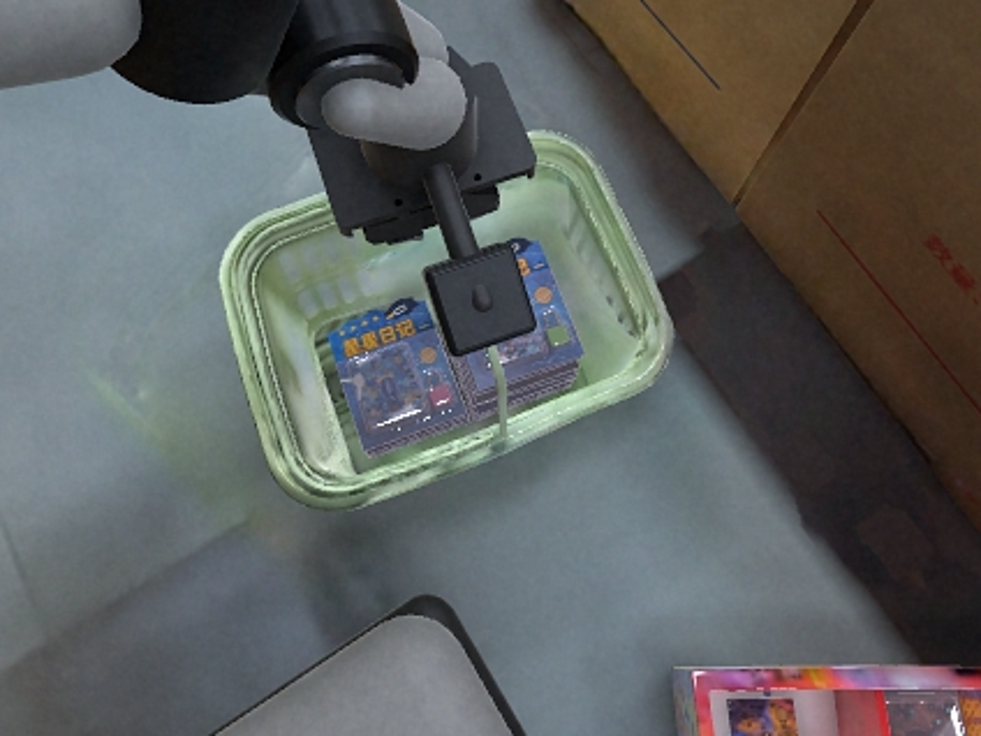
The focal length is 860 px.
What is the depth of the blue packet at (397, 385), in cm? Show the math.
True size ≈ 11.9 cm
Opposite edges: (371, 312), (415, 432)
Size in the image = sqrt((415 - 371)^2 + (432 - 312)^2) = 128 px
Depth = focal length * true size / size in the image = 860 * 11.9 / 128 = 80.0 cm
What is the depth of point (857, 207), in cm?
70.0
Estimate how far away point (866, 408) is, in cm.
81.2
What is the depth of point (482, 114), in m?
0.429
